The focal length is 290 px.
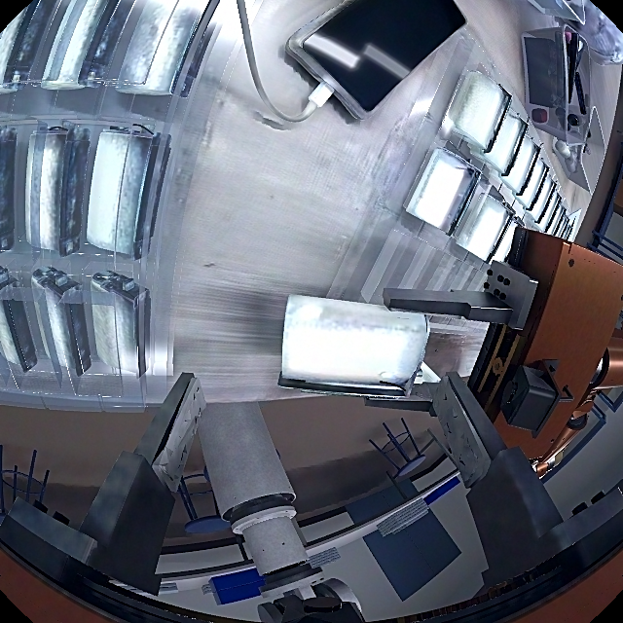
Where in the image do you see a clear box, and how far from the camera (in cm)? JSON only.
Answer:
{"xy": [547, 94], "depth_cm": 18.5}

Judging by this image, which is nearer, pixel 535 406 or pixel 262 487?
pixel 535 406

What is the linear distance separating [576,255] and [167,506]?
0.197 metres

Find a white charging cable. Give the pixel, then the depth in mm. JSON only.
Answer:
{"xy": [326, 91], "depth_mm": 150}

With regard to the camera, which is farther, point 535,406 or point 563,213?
point 563,213

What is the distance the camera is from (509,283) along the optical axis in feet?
0.410

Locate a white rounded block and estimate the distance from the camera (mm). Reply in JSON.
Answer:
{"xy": [356, 335], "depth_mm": 129}

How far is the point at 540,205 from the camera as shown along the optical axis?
29.5 centimetres

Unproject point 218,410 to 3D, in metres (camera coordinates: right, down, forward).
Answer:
(-0.205, 0.218, 0.588)

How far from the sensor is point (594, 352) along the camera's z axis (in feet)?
0.392

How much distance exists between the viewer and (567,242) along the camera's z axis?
0.097 meters

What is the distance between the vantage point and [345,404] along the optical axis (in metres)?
1.923

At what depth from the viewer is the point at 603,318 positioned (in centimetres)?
11.0

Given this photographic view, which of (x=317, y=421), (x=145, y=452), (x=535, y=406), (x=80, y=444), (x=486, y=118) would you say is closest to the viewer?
(x=145, y=452)

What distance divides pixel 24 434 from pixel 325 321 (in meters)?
1.904

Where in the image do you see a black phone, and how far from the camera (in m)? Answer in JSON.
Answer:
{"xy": [393, 31], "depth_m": 0.129}

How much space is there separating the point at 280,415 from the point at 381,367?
1.668 m

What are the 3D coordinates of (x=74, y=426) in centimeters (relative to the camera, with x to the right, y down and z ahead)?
(-123.4, 60.1, 105.4)

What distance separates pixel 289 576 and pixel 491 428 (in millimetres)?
506

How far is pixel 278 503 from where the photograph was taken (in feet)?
1.484

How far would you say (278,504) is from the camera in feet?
1.477
